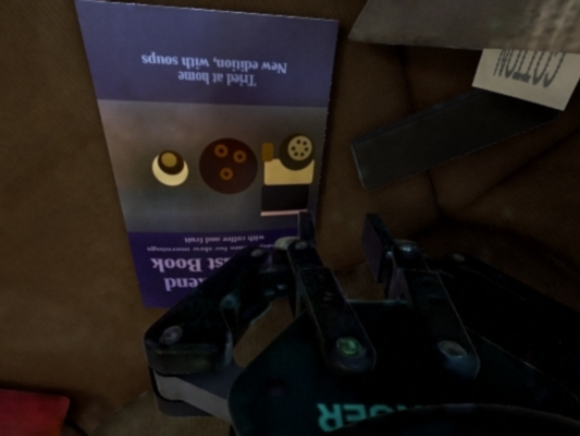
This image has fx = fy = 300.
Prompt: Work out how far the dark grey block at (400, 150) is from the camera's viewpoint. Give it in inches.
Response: In this image, the depth of the dark grey block at (400, 150) is roughly 8.9 inches.

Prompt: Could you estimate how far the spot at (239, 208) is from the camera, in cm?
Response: In this image, the depth of the spot at (239, 208) is roughly 23.6 centimeters.

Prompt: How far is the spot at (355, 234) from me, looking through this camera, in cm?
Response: The camera sees the spot at (355, 234) at a depth of 27.7 centimeters.

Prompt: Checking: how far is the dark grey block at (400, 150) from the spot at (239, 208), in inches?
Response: Going straight from the dark grey block at (400, 150) to the spot at (239, 208) covers 5.1 inches.

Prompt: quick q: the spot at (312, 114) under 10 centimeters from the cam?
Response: No.

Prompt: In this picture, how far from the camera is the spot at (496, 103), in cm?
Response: The spot at (496, 103) sits 21.5 centimeters from the camera.

